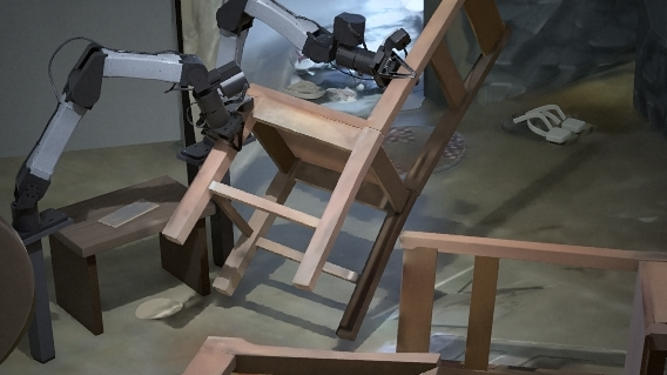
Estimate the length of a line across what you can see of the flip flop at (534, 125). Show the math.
Actual span ≈ 25.5 cm
Edges: (502, 119), (577, 135)
Span in pixels = √((577 − 502)² + (135 − 119)²) = 77 px
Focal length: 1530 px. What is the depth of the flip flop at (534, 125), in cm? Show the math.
Distance = focal length × actual span ÷ span in pixels = 1530 × 25.5 ÷ 77 = 506.7 cm
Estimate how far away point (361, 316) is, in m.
3.680
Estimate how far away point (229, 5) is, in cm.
370.4
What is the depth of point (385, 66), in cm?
354.2
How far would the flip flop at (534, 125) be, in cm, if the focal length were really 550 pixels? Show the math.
Distance = focal length × actual span ÷ span in pixels = 550 × 25.5 ÷ 77 = 182.1 cm
